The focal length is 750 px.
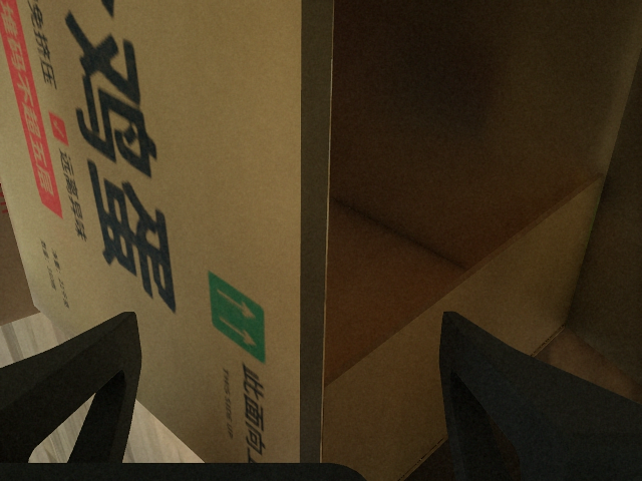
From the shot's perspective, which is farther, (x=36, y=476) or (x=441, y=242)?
(x=441, y=242)

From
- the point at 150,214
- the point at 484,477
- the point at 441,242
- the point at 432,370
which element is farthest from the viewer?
the point at 441,242

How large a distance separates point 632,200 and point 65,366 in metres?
0.488

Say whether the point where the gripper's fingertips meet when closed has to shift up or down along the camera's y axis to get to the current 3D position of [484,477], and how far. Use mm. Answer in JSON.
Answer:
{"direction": "down", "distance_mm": 25}

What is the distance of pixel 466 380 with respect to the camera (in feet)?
0.479

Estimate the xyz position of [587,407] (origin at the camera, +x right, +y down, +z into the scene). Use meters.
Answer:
(0.038, 0.024, 0.107)

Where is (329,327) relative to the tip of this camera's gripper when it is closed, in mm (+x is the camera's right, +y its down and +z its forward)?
(14, 50, 451)

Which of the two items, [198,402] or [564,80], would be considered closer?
[198,402]

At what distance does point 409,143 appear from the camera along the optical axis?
0.673 metres

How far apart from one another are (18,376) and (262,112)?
0.662 feet

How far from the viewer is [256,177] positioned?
0.330 m

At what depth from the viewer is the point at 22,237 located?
23.17 inches

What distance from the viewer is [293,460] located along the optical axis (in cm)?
41.9

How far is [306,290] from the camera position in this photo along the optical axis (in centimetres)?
13.7

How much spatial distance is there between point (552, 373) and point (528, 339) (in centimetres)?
47.7

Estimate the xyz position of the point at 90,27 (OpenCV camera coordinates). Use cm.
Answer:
(-11.5, -10.6, 37.6)

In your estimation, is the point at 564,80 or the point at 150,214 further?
the point at 564,80

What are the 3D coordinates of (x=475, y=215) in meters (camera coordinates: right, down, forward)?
(0.134, -0.021, 0.654)

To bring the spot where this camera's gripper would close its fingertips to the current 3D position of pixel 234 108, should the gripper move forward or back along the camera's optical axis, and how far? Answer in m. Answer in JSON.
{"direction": "forward", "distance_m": 0.146}

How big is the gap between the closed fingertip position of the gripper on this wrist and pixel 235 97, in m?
0.166

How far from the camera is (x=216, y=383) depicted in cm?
44.9

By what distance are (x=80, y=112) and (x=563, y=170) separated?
0.352 metres

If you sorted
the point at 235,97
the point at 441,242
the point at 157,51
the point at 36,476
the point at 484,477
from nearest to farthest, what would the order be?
the point at 36,476 < the point at 484,477 < the point at 235,97 < the point at 157,51 < the point at 441,242

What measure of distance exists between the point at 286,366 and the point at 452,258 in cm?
34.8

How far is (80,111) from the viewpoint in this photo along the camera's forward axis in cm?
42.4

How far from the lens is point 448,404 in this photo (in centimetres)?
16.3

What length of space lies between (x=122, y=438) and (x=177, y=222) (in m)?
0.246
